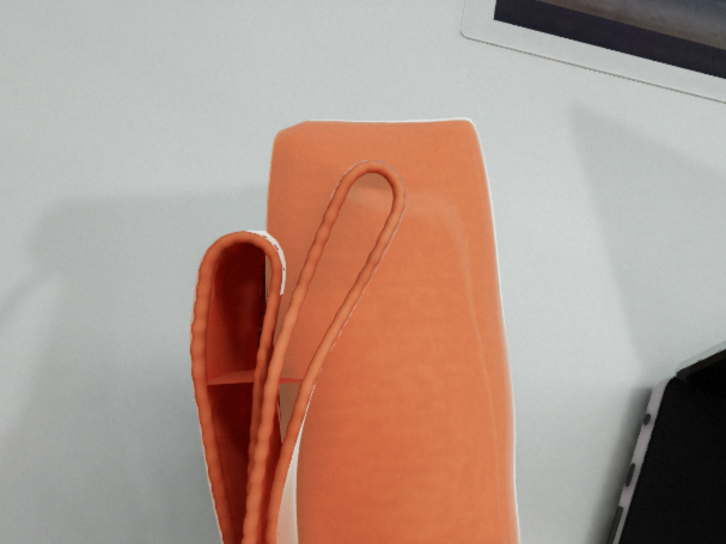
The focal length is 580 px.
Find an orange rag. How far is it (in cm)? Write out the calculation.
Location: (380, 368)
Edge pixels: (190, 357), (506, 342)
Apparent size = √((506 - 190)² + (357 - 342)²) = 316 px
Physical size ≈ 5.3 cm
Distance from the camera = focal length · physical size / apparent size = 580 · 5.3 / 316 = 9.7 cm
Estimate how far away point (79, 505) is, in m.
0.194
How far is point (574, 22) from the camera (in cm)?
28.1
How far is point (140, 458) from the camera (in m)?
0.200
